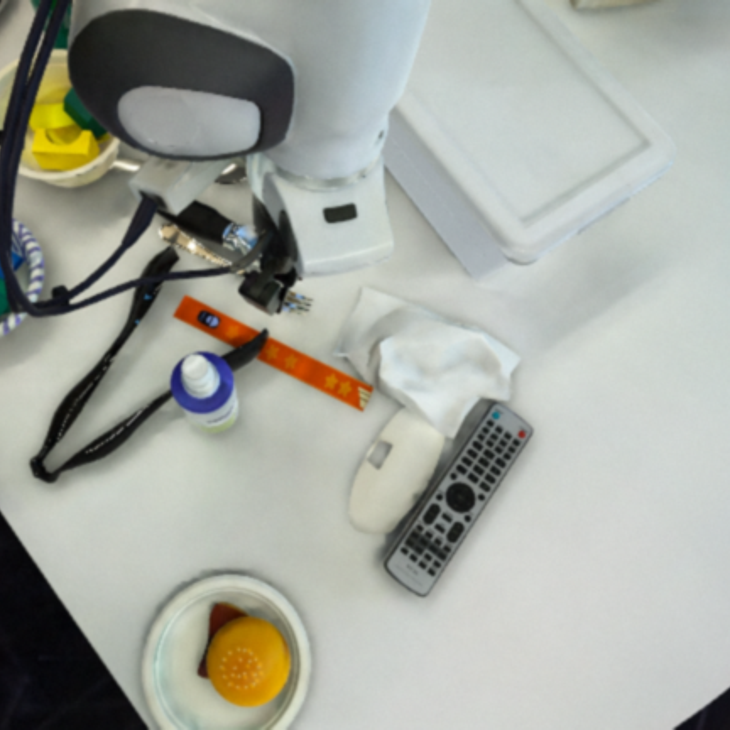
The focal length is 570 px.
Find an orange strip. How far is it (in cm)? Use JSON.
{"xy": [316, 374], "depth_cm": 59.4}
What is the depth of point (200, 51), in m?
0.253
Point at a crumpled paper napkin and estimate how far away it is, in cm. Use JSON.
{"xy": [458, 372], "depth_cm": 59.1}
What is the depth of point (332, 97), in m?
0.283
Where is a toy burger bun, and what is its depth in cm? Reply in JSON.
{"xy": [249, 651], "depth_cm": 50.4}
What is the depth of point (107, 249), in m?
0.622
